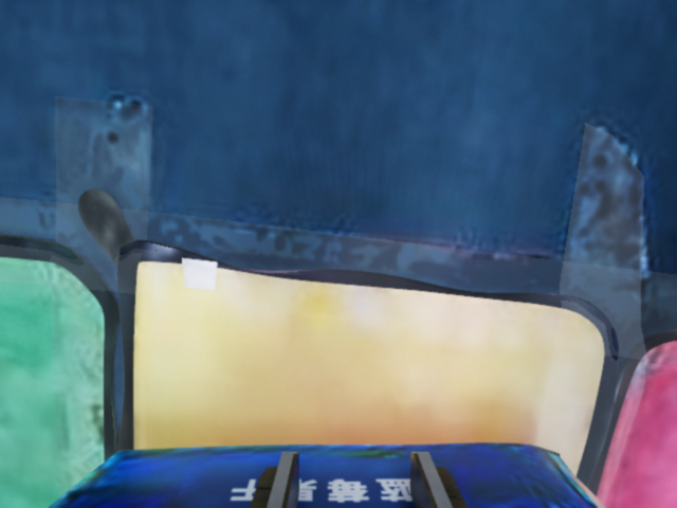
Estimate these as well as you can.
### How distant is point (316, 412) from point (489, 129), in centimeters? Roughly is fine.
19cm

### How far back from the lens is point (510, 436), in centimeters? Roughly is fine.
19cm

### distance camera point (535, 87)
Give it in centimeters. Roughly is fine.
17cm

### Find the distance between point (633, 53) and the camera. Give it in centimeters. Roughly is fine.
16cm

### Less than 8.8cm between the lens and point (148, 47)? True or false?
false

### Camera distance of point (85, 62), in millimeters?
169mm

